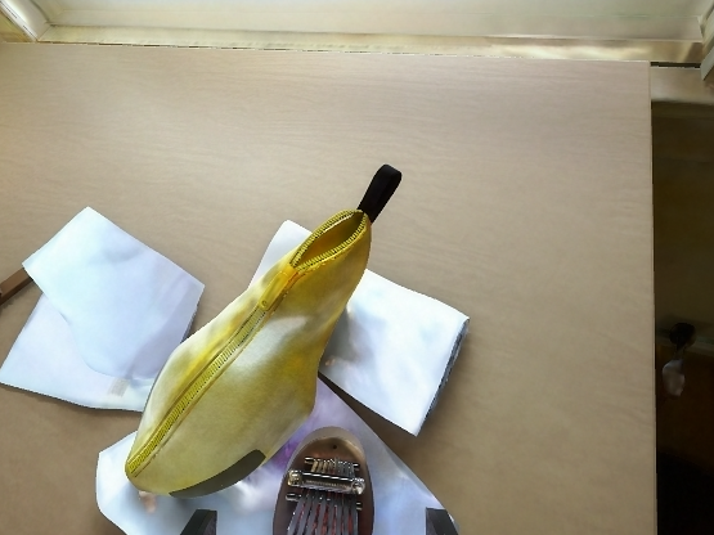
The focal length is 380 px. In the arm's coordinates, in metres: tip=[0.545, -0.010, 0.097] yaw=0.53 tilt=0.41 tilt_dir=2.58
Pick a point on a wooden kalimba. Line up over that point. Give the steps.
Wooden kalimba: at (309, 517)
Where the gripper would land: (353, 505)
Gap right in the image ≈ -0.022 m
Gap up in the image ≈ -0.004 m
Image right, in the arm's axes = (cos(yaw), sin(yaw)) = (cos(0.53), sin(0.53)) = (0.863, 0.506)
Image up, in the arm's axes = (-sin(yaw), cos(yaw)) = (-0.506, 0.863)
Move = gap right * image right + gap up * image up = -0.022 * (0.863, 0.506) + (-0.004) * (-0.506, 0.863) = (-0.017, -0.015) m
Goal = tip + move = (0.545, -0.010) + (-0.017, -0.015) = (0.528, -0.025) m
Length of the move = sqrt((-0.017)^2 + (-0.015)^2) = 0.023 m
Already lined up (within 0.02 m)? 0.023 >= 0.02, so no
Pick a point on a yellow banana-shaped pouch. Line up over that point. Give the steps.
Yellow banana-shaped pouch: at (265, 390)
Where the gripper would land: (353, 505)
Gap right in the image ≈ -0.045 m
Gap up in the image ≈ 0.054 m
Image right, in the arm's axes = (cos(yaw), sin(yaw)) = (cos(0.53), sin(0.53)) = (0.863, 0.506)
Image up, in the arm's axes = (-sin(yaw), cos(yaw)) = (-0.506, 0.863)
Move = gap right * image right + gap up * image up = -0.045 * (0.863, 0.506) + 0.054 * (-0.506, 0.863) = (-0.066, 0.024) m
Goal = tip + move = (0.545, -0.010) + (-0.066, 0.024) = (0.479, 0.014) m
Length of the move = sqrt((-0.066)^2 + 0.024^2) = 0.070 m
Already lined up (within 0.02 m)? 0.070 >= 0.02, so no
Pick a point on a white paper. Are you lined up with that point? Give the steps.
White paper: at (100, 275)
Where the gripper would land: (353, 505)
Gap right in the image ≈ -0.210 m
Gap up in the image ≈ 0.153 m
Image right, in the arm's axes = (cos(yaw), sin(yaw)) = (cos(0.53), sin(0.53)) = (0.863, 0.506)
Image up, in the arm's axes = (-sin(yaw), cos(yaw)) = (-0.506, 0.863)
Move = gap right * image right + gap up * image up = -0.210 * (0.863, 0.506) + 0.153 * (-0.506, 0.863) = (-0.259, 0.026) m
Goal = tip + move = (0.545, -0.010) + (-0.259, 0.026) = (0.286, 0.016) m
Length of the move = sqrt((-0.259)^2 + 0.026^2) = 0.260 m
Lined up (within 0.02 m)? 0.260 >= 0.02, so no
